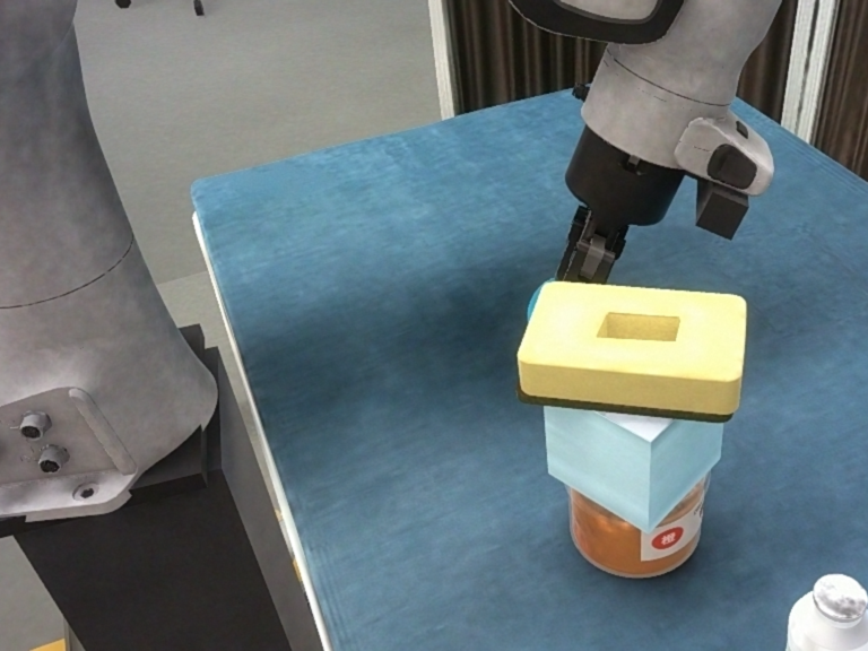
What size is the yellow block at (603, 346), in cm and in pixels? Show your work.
True size ~ 10.9 cm
Endpoints: (523, 338), (743, 360)
Apparent size = sqrt((743 - 523)**2 + (360 - 338)**2) = 221 px
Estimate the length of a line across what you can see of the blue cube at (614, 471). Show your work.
True size ~ 8.4 cm
Endpoints: (548, 465), (700, 480)
Apparent size = sqrt((700 - 548)**2 + (480 - 465)**2) = 153 px
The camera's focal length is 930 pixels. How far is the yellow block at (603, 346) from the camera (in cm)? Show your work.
Distance from the camera = focal length * true size / apparent size = 930 * 10.9 / 221 = 45.9 cm
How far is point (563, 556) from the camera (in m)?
0.560
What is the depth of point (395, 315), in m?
0.759
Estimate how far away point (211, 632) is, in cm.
73.1
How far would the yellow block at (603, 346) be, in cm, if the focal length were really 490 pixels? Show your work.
Distance from the camera = focal length * true size / apparent size = 490 * 10.9 / 221 = 24.2 cm
